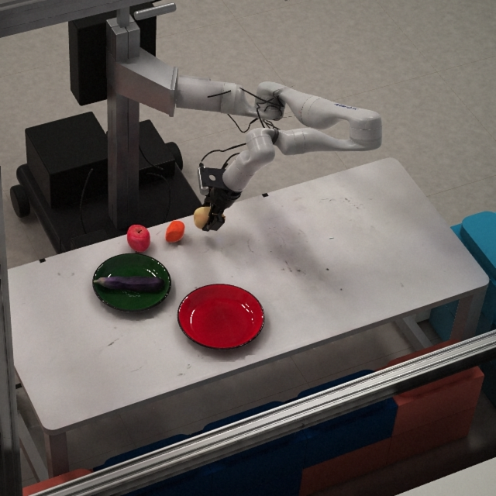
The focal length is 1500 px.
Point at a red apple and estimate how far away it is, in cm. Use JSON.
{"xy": [139, 243], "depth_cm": 437.7}
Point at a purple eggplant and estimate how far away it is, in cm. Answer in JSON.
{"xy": [125, 283], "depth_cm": 428.9}
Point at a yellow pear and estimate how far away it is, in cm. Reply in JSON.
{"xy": [200, 221], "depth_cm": 438.5}
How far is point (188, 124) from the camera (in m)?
5.63
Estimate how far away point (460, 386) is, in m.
4.46
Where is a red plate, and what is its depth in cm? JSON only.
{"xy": [225, 311], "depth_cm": 426.9}
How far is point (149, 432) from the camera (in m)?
4.63
